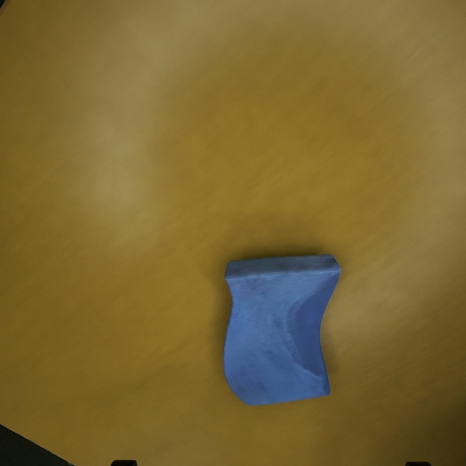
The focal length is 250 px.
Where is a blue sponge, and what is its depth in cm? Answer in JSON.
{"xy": [267, 347], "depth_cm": 15.8}
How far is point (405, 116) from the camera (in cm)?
13.1
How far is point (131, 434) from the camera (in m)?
0.206
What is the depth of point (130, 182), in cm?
14.0
